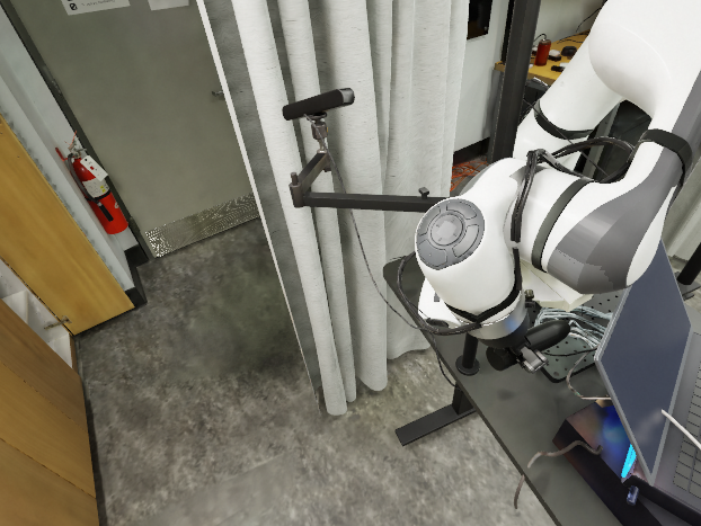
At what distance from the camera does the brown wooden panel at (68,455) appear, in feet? ~4.8 ft
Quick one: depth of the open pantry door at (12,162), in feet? ~5.3 ft
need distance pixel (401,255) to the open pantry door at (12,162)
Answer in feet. ~5.3 ft
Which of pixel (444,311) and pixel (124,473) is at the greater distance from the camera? pixel (124,473)
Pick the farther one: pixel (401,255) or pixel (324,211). pixel (401,255)
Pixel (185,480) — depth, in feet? ~5.4 ft
